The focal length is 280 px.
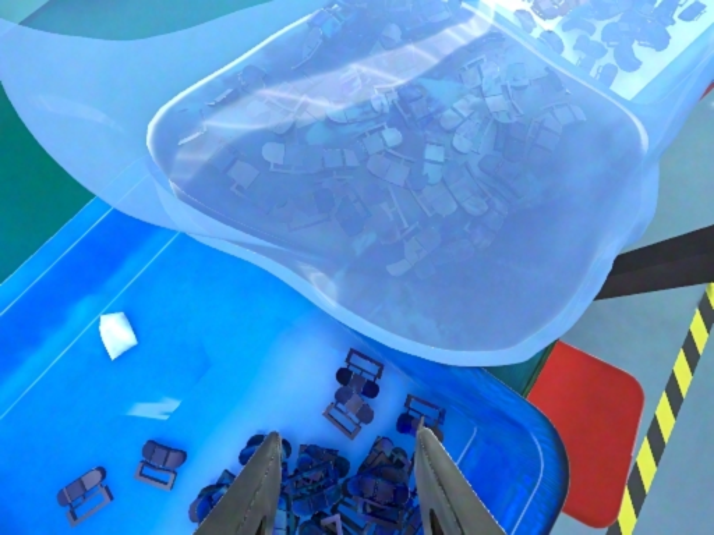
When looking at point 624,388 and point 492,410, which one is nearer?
point 492,410

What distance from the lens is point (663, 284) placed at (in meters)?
0.423

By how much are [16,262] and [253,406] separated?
22.2cm

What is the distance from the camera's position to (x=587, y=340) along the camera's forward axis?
0.897 m

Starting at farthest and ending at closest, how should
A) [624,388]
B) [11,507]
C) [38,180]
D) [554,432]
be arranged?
[624,388] > [38,180] > [11,507] > [554,432]

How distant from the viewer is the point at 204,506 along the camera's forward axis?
6.19 inches

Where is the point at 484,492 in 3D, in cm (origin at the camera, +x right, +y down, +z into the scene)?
(7.3, 12.9, 15.9)

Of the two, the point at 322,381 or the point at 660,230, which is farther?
the point at 660,230

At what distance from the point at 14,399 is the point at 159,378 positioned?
0.317 ft

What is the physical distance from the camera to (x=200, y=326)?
0.202m

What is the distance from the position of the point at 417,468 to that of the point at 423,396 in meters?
0.110

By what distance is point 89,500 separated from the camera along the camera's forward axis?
17.6cm

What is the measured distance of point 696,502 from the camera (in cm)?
78.8

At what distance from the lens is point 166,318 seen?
8.02 inches

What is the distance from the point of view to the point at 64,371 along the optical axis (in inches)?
7.68

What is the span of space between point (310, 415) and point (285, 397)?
0.021 metres

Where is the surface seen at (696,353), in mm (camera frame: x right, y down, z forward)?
(1080, 273, 885)
